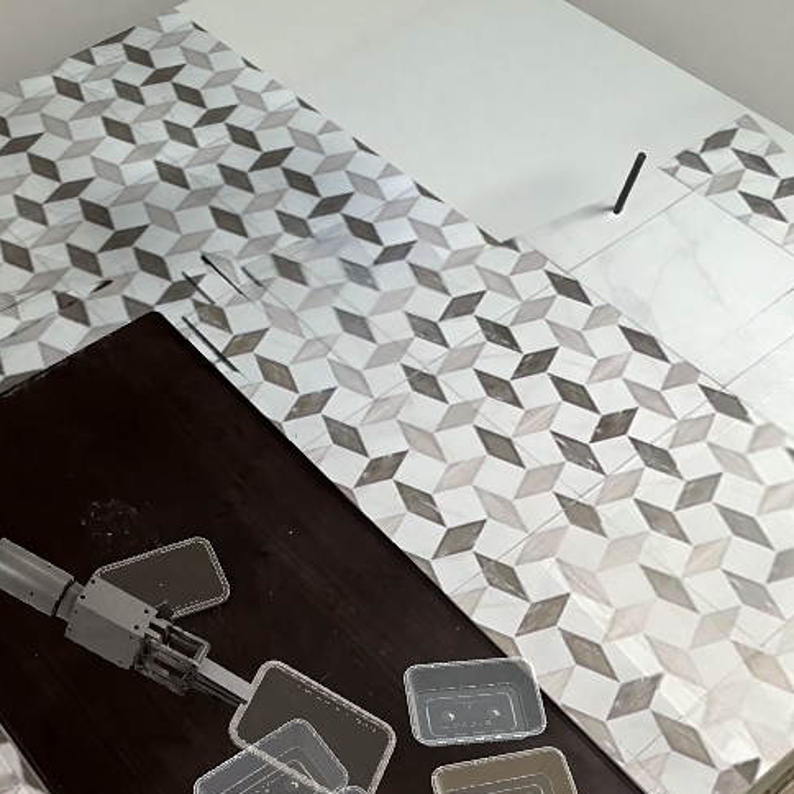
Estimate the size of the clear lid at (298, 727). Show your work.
True size ≈ 16.8 cm
Edges: (249, 699), (382, 775)
Size in pixels = sqrt((382 - 249)^2 + (775 - 699)^2) = 153 px
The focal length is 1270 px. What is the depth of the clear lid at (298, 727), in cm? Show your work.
Depth = focal length * true size / size in pixels = 1270 * 16.8 / 153 = 139.5 cm
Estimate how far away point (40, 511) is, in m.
1.859
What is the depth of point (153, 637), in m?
1.359
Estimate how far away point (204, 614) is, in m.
1.756
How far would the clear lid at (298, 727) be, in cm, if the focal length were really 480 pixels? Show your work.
Depth = focal length * true size / size in pixels = 480 * 16.8 / 153 = 52.7 cm
